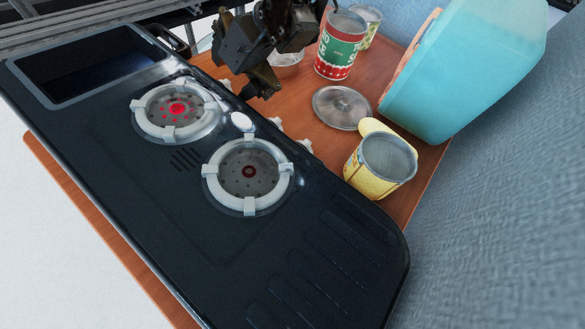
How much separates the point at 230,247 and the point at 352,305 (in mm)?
107

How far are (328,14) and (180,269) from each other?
366 millimetres

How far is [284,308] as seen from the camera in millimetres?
161

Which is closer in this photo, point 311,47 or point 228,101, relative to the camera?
point 228,101

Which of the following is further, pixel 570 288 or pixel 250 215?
pixel 250 215

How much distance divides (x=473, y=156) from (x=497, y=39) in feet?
0.399

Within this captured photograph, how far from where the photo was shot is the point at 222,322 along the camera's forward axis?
0.151 m

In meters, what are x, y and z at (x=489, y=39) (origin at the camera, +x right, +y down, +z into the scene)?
(0.195, -0.124, 0.213)

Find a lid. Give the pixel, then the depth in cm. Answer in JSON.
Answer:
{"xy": [344, 105], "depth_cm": 32.7}

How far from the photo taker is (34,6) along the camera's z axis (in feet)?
1.256

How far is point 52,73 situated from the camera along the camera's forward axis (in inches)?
10.53

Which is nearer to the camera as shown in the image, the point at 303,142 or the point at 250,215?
the point at 250,215

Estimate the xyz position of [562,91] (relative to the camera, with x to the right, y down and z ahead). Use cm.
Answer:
(24.0, -6.5, 19.1)

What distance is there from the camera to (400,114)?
305 millimetres

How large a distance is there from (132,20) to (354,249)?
49.2 centimetres

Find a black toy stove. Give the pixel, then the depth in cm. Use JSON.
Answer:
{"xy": [285, 240], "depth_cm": 18.6}

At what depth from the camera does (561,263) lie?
0.102 m

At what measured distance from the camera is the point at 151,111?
0.232 m

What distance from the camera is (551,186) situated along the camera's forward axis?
13.4 cm
